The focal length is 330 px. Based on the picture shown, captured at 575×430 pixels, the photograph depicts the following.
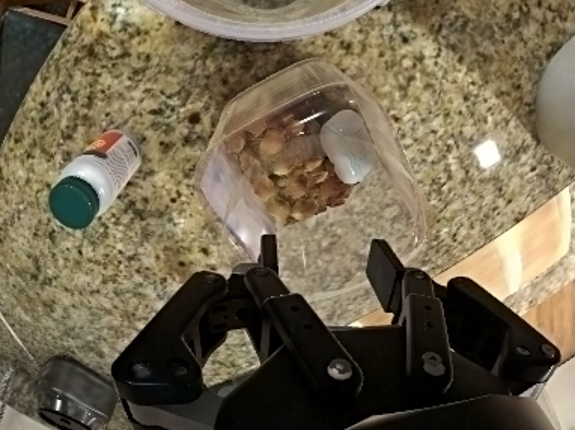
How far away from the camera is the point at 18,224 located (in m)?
0.333

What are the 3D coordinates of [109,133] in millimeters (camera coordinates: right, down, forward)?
(-163, -78, 270)

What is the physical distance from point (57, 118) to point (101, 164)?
11.2 cm

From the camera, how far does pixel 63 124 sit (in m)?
0.273

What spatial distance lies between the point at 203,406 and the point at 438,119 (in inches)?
12.26

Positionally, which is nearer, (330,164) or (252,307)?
(252,307)

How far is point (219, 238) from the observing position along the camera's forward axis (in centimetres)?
35.9

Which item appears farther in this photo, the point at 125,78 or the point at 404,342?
the point at 125,78

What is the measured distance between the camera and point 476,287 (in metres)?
0.118

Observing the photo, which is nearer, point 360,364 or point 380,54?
point 360,364

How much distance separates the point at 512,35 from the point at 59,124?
45.6 cm

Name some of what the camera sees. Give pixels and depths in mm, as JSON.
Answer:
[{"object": "bottle", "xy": [95, 167], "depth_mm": 220}, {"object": "wooden chair", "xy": [8, 74], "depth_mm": 498}]

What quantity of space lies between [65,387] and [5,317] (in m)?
0.176

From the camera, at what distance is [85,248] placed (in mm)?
359

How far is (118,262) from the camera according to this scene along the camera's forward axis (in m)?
0.373

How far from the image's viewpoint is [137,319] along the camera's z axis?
0.434 m

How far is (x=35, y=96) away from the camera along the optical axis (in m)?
0.252

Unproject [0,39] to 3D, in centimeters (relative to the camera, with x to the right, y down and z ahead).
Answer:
(-60.8, -39.9, 46.0)
